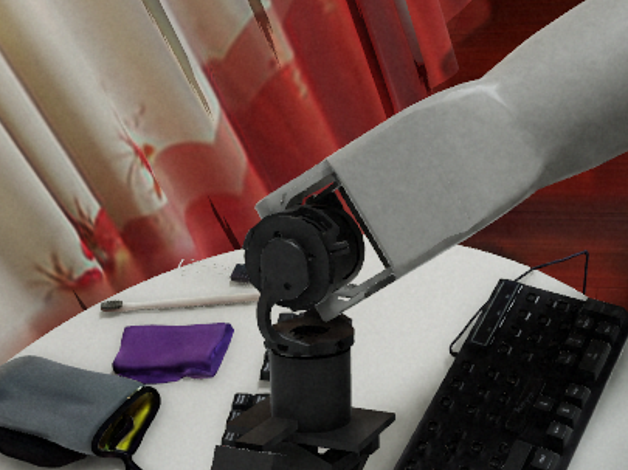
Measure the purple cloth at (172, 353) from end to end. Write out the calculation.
Real span ~ 10.7 cm
Opposite edges: (116, 355), (226, 352)
Apparent span = sqrt((226 - 116)**2 + (355 - 352)**2) = 110 px
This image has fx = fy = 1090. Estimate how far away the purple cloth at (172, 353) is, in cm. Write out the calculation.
Distance from the camera = focal length * real span / apparent span = 1090 * 10.7 / 110 = 106.0 cm
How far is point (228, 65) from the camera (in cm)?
161.0
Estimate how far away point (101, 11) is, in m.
1.316
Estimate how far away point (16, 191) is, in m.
1.148
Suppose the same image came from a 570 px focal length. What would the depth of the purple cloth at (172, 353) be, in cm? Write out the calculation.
Distance from the camera = focal length * real span / apparent span = 570 * 10.7 / 110 = 55.4 cm
